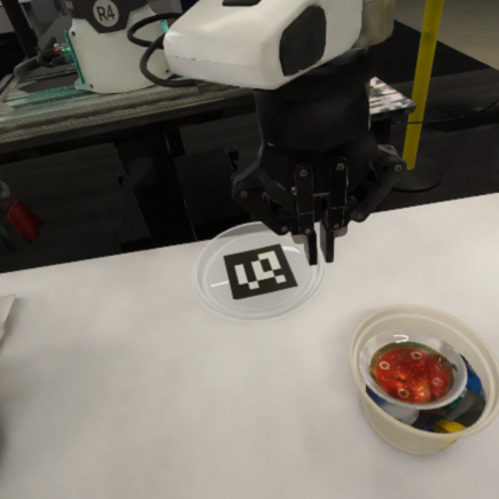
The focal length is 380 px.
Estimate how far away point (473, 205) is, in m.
0.55
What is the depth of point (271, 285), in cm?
31.9
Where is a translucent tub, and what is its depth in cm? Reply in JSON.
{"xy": [375, 321], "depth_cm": 34.7}
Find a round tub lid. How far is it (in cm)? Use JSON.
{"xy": [246, 285], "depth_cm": 32.0}
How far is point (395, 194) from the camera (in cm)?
184.6
